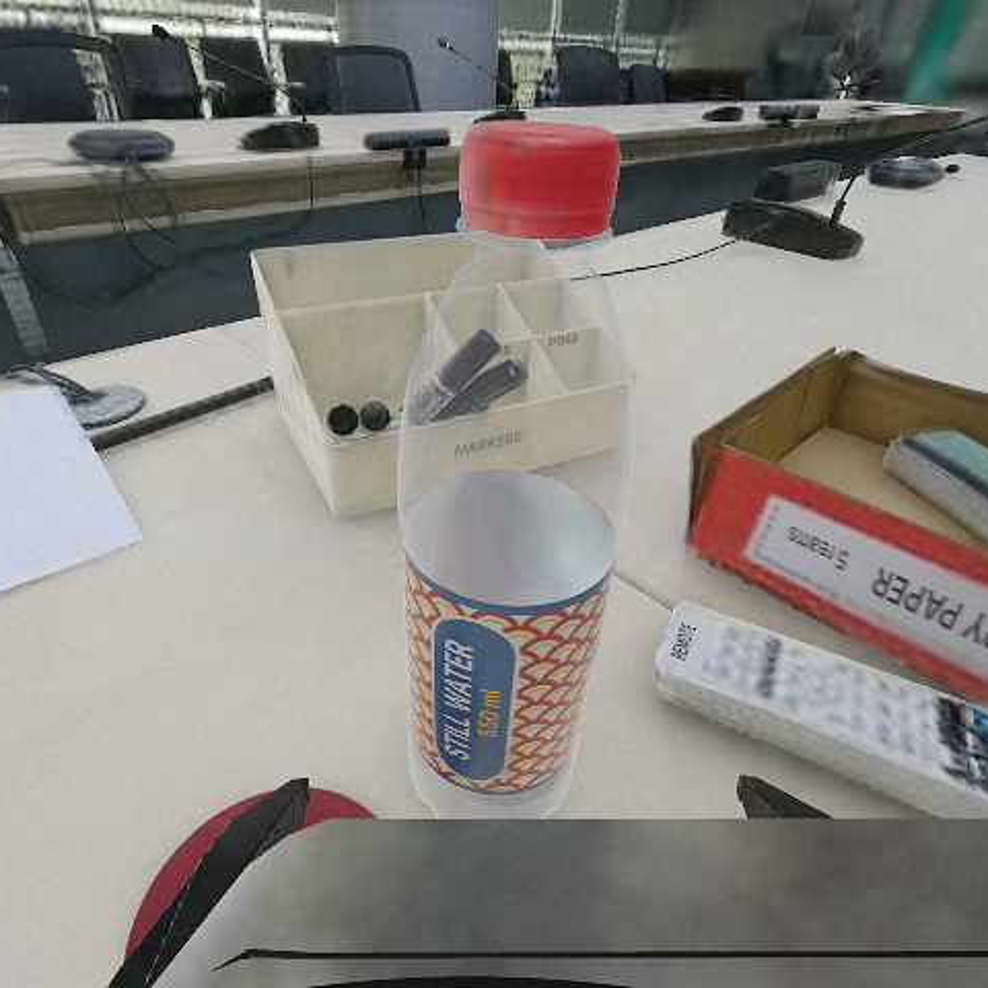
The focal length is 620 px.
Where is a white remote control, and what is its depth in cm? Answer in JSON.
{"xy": [912, 725], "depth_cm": 25.0}
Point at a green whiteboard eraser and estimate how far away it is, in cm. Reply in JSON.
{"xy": [954, 482], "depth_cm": 39.1}
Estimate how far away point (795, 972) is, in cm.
1.4
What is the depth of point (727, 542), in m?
0.345
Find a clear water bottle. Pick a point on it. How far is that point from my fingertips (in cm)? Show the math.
Where the fingertips would meet: at (531, 765), depth ≈ 12.2 cm
Clear water bottle: at (530, 453), depth ≈ 13.5 cm
Forward = object depth − fingertip depth = 13.5 − 12.2 = 1.3 cm
Right of the fingertips ≈ 0.1 cm
Down from the fingertips ≈ -6.2 cm
Total distance = √(forward² + right² + down²) = √(1.3² + 0.1² + (-6.2)²) = 6.3 cm
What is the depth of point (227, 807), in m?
0.233
